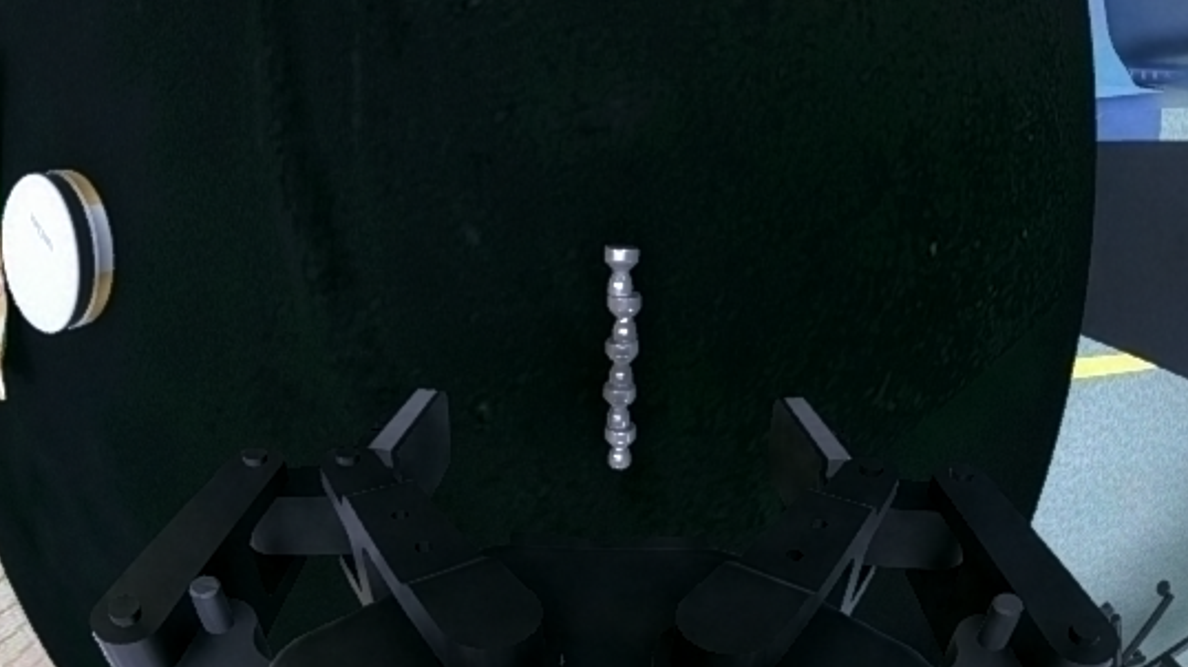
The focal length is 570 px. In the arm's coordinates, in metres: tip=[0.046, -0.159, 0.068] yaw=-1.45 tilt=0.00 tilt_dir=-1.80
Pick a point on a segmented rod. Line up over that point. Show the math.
Segmented rod: at (619, 458)
Where the gripper would land: (610, 362)
Gap right in the picture ≈ 0.004 m
Gap up in the picture ≈ -0.033 m
Picture right, in the arm's axes = (cos(yaw), sin(yaw)) = (cos(-1.45), sin(-1.45)) = (0.121, -0.993)
Picture up, in the arm's axes = (-sin(yaw), cos(yaw)) = (0.993, 0.121)
Move = gap right * picture right + gap up * picture up = 0.004 * (0.121, -0.993) + (-0.033) * (0.993, 0.121) = (-0.032, -0.008) m
Goal = tip + move = (0.046, -0.159) + (-0.032, -0.008) = (0.014, -0.167) m
Length of the move = sqrt((-0.032)^2 + (-0.008)^2) = 0.033 m
Lined up to begin with (within 0.02 m)? 0.033 >= 0.02, so no
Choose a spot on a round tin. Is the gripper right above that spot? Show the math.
Round tin: at (107, 250)
Where the gripper would land: (610, 362)
Gap right in the picture ≈ -0.226 m
Gap up in the picture ≈ 0.035 m
Picture right, in the arm's axes = (cos(yaw), sin(yaw)) = (cos(-1.45), sin(-1.45)) = (0.121, -0.993)
Picture up, in the arm's axes = (-sin(yaw), cos(yaw)) = (0.993, 0.121)
Move = gap right * picture right + gap up * picture up = -0.226 * (0.121, -0.993) + 0.035 * (0.993, 0.121) = (0.007, 0.229) m
Goal = tip + move = (0.046, -0.159) + (0.007, 0.229) = (0.053, 0.070) m
Length of the move = sqrt(0.007^2 + 0.229^2) = 0.229 m
Lined up (within 0.02 m)? 0.229 >= 0.02, so no
